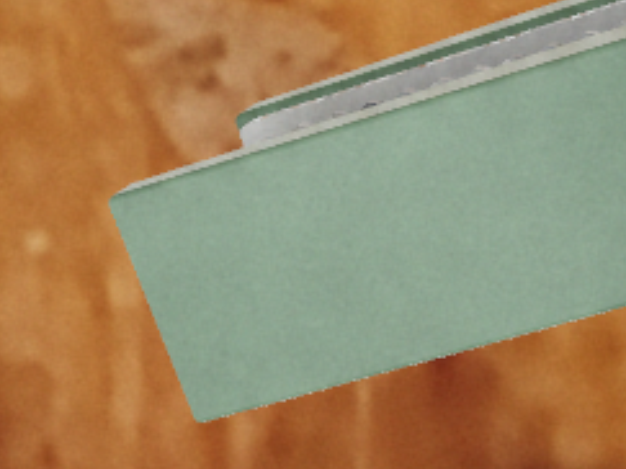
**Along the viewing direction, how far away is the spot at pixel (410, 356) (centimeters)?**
46.7 cm

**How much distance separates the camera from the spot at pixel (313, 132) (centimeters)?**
46.6 cm

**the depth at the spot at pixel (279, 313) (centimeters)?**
47.2 cm

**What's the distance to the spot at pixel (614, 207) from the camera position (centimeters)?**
45.2 cm

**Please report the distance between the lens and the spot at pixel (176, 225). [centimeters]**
47.5 cm

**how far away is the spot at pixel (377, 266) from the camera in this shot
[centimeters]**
46.6 cm

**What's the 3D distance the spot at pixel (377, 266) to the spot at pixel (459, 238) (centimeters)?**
0.9 cm

